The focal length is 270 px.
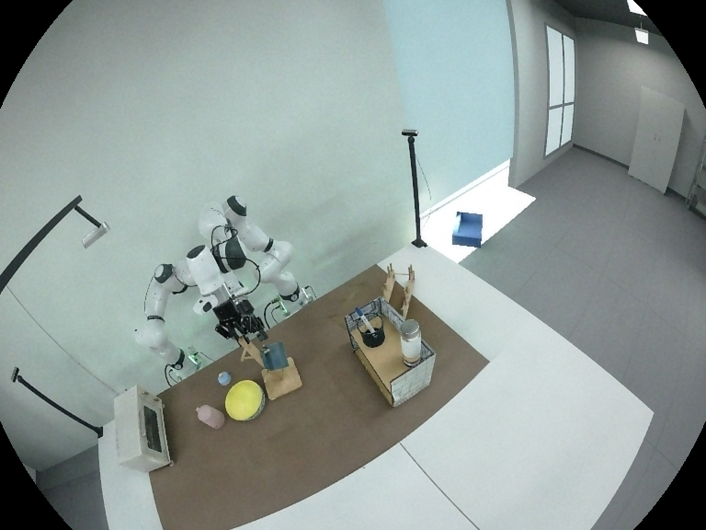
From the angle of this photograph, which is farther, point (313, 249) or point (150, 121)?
point (313, 249)

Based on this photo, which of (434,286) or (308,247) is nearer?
(434,286)

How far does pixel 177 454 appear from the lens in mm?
794

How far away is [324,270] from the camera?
2.007 m

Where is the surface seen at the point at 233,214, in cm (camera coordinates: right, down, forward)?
(-52.6, -22.0, 107.1)

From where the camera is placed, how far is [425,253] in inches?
56.83

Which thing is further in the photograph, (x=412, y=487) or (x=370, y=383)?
(x=370, y=383)

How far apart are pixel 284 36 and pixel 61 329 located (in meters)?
2.286

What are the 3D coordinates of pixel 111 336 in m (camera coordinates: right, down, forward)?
(-1.630, 0.481, 1.225)

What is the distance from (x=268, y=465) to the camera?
761 millimetres

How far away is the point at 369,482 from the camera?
2.217ft

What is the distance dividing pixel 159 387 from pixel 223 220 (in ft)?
5.802

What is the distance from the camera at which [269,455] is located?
0.793 m

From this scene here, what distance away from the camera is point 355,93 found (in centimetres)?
141.8

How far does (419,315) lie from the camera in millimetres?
1152

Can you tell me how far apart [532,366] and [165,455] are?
5.217ft

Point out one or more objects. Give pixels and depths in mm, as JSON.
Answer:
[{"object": "cylindrical container", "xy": [414, 342], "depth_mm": 712}, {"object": "toaster oven", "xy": [141, 409], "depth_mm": 792}, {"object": "wooden plate rack", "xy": [390, 278], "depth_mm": 1244}, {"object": "pink mug", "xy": [208, 414], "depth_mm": 854}, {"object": "teal mug", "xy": [272, 359], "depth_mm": 905}, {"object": "yellow plate", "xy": [242, 405], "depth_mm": 942}]

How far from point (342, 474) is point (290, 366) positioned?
1.670 ft
